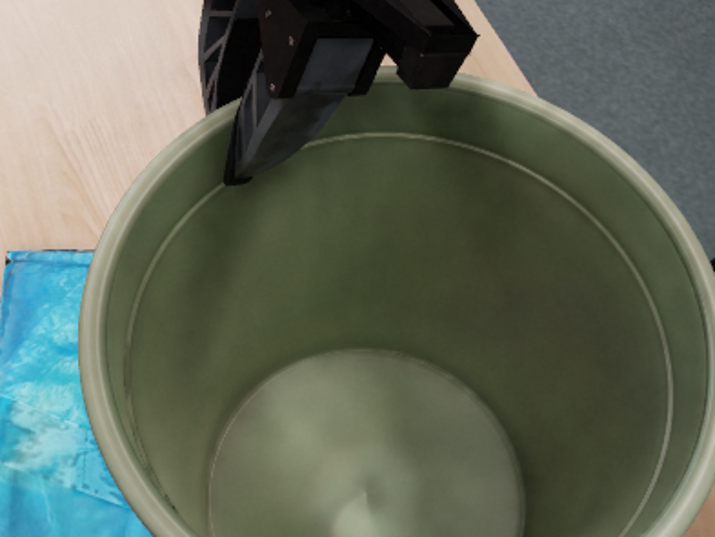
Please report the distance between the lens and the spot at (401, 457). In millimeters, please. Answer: 500
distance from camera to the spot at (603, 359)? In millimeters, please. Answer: 400
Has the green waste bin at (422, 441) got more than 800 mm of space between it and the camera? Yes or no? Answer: no
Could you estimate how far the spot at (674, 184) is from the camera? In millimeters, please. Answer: 1500
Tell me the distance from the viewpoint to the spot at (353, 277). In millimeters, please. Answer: 473
